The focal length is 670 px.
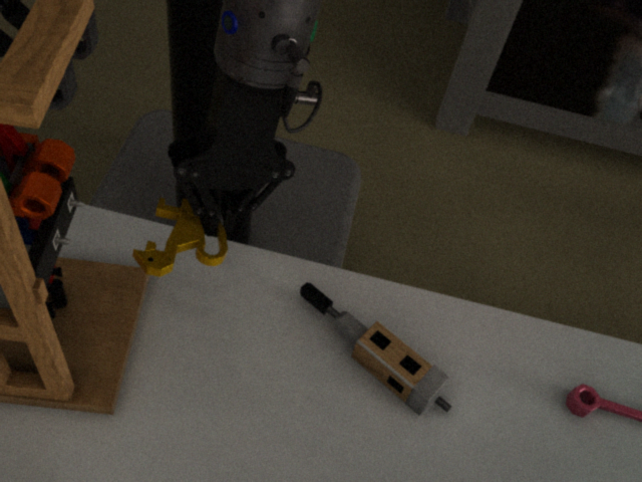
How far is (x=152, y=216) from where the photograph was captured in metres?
1.210

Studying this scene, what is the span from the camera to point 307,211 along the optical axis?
1.268 meters

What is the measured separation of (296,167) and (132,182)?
1.042ft

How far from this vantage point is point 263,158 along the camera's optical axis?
47.5 centimetres

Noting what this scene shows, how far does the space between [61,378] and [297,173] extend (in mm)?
914

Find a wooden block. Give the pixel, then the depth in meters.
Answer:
[368, 352], 0.520 meters

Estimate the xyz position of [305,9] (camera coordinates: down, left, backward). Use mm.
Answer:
(-133, 9, -383)

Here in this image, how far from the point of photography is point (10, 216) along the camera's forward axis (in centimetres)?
32.7

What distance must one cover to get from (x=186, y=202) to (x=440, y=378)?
241 millimetres

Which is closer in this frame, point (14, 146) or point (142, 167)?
point (14, 146)

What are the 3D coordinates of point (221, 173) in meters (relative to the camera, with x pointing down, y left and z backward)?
(-0.048, 0.071, -0.472)

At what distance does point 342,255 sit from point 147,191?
38.2 cm

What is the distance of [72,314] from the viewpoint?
1.703 ft

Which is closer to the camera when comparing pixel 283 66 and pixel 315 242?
pixel 283 66

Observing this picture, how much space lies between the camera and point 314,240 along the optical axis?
1.228m

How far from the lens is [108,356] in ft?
1.647

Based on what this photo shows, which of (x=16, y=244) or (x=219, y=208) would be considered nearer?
(x=16, y=244)

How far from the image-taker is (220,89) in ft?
1.424
